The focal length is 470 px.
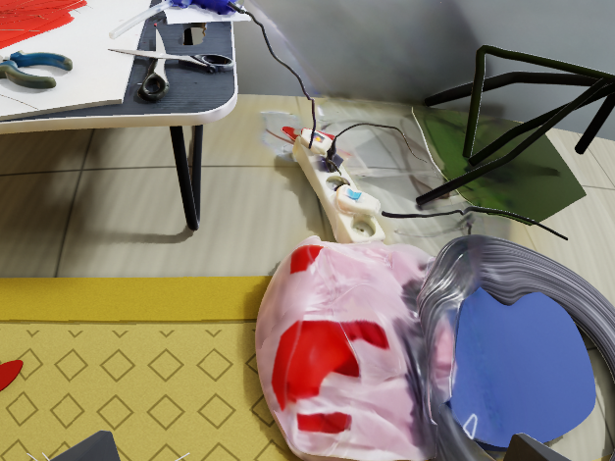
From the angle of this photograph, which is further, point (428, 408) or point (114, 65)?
point (428, 408)

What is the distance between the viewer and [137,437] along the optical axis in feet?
1.51

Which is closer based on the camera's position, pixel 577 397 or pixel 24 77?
pixel 24 77

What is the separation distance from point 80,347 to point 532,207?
83.4cm

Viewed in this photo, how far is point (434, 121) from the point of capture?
0.99m

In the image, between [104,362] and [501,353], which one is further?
[501,353]

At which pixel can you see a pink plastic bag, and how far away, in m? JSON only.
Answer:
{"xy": [355, 331], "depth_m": 0.516}

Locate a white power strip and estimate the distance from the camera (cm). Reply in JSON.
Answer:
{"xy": [352, 207], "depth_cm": 68.8}

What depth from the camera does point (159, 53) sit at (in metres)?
0.50

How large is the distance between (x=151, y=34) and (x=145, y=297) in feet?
1.14

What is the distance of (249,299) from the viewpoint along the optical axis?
1.992 feet

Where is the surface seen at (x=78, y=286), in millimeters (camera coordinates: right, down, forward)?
(-307, 71, 571)

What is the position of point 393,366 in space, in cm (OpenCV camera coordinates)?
(10.3, 16.1, 53.1)

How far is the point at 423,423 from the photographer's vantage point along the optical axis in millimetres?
511

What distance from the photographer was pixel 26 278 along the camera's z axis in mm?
562

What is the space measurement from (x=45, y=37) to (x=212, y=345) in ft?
1.52

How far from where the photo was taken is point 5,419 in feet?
1.42

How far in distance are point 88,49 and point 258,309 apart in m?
0.40

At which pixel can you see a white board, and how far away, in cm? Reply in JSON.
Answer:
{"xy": [111, 75], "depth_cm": 46.7}

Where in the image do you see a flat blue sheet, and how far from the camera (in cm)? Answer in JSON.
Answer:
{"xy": [491, 399], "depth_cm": 53.9}

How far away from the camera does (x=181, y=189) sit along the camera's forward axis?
599 millimetres
